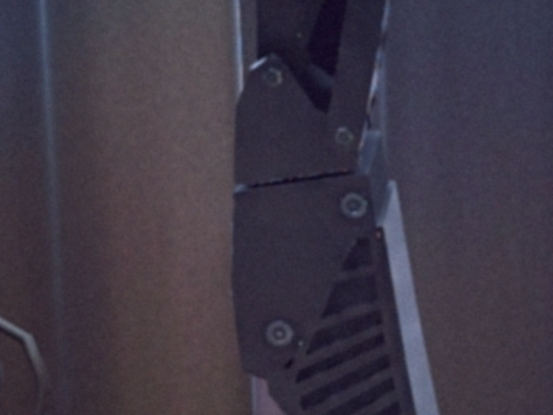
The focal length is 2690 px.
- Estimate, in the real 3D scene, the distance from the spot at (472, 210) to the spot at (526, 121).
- 0.09 metres.
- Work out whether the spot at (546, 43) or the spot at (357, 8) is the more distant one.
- The spot at (546, 43).
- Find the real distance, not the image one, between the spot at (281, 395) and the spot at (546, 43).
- 1.86 metres.
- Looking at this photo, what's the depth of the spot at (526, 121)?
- 2.32 metres.
